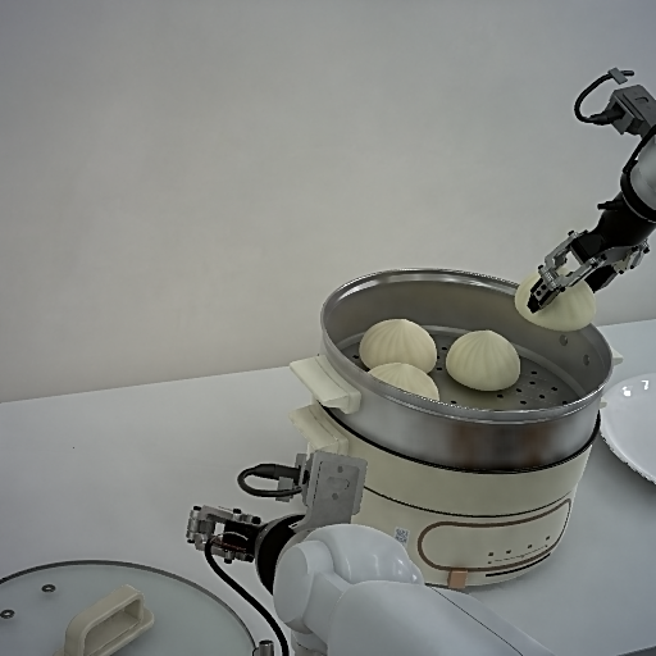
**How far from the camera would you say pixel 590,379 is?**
Around 1.80 m

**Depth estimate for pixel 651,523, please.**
Around 1.88 m

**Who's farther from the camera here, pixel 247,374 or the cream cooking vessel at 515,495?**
Pixel 247,374

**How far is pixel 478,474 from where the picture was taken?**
Around 1.64 m

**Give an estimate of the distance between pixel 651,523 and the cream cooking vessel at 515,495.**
Around 0.28 m

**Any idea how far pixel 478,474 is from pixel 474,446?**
Around 0.03 m

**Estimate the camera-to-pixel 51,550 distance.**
Around 1.69 m

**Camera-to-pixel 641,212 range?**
Around 1.60 m

